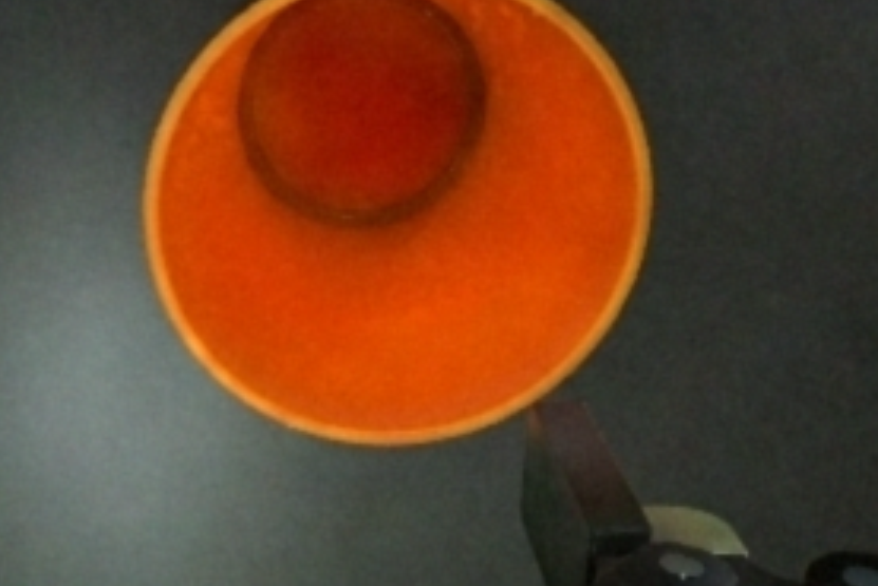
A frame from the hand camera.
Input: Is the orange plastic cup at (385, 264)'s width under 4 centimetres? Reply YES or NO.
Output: NO
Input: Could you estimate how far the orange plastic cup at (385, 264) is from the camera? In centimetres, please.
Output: 25.4 centimetres
